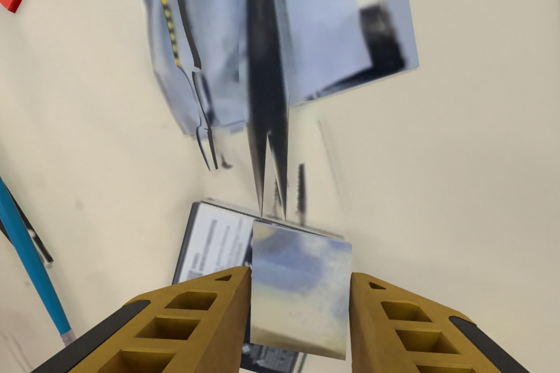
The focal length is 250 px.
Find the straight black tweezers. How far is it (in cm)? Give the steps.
Pixel: (266, 77)
Edges: (242, 103), (289, 95)
Span in pixels = sqrt((289 - 242)^2 + (103 - 95)^2) = 48 px
Real span ≈ 2.0 cm
Distance = focal length * real span / span in pixels = 250 * 2.0 / 48 = 10.4 cm
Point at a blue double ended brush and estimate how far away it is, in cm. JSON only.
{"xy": [14, 216], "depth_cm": 11.1}
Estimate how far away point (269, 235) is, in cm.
9.3
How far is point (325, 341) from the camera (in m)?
0.09
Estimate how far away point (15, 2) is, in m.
0.10
